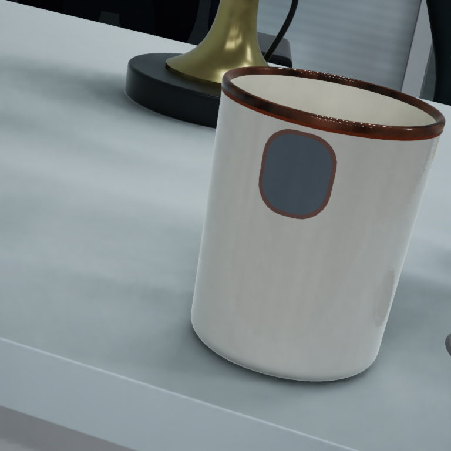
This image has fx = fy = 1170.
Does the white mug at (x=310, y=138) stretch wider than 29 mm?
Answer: Yep
